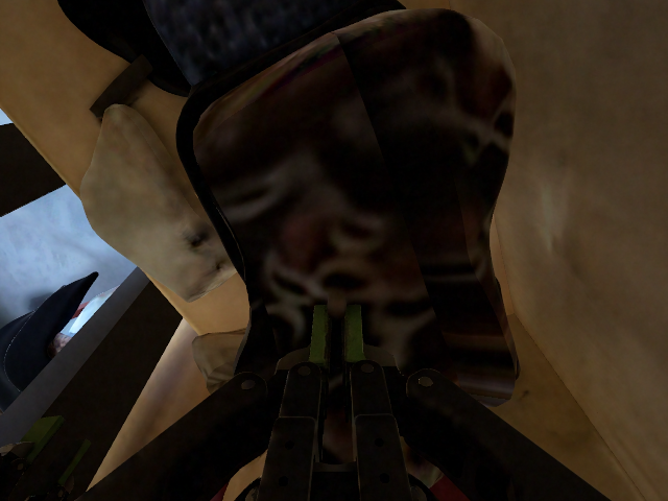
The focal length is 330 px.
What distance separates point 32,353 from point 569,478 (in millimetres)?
1447

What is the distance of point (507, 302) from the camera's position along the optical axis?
0.56 meters

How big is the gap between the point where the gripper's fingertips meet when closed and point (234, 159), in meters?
0.10

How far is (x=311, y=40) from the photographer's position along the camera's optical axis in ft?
0.89

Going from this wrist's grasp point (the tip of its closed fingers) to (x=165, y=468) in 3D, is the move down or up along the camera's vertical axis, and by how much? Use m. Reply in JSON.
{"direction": "down", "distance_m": 0.021}

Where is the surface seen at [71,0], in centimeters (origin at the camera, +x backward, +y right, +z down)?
(-35.1, -27.6, -26.3)

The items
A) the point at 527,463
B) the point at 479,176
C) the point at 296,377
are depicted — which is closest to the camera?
the point at 527,463

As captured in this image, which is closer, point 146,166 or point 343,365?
point 343,365

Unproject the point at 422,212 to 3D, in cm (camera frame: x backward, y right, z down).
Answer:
(-18.1, 4.8, -2.1)

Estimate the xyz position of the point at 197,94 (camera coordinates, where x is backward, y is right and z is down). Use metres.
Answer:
(-0.309, -0.126, -0.145)

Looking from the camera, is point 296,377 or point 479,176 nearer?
point 296,377

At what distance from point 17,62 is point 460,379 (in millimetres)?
566

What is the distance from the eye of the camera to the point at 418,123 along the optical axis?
162 millimetres

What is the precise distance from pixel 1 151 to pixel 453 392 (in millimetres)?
851

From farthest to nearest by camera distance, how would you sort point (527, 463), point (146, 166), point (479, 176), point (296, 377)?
point (146, 166), point (479, 176), point (296, 377), point (527, 463)

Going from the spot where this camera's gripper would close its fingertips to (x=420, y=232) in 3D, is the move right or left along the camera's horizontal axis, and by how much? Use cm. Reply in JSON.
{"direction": "right", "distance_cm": 4.7}

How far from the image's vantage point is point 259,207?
18.4cm

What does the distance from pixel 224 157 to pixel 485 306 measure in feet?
0.56

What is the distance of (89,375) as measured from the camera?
2.024 feet

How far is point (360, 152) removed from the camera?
0.489ft

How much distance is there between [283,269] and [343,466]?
109 mm

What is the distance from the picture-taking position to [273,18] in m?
0.30

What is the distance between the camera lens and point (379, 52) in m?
0.15

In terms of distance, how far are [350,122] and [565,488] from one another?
0.14 m

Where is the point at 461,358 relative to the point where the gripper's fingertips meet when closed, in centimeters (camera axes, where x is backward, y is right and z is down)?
(-6.9, 8.7, 3.9)

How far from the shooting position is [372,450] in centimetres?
8.5

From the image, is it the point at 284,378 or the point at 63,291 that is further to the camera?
the point at 63,291
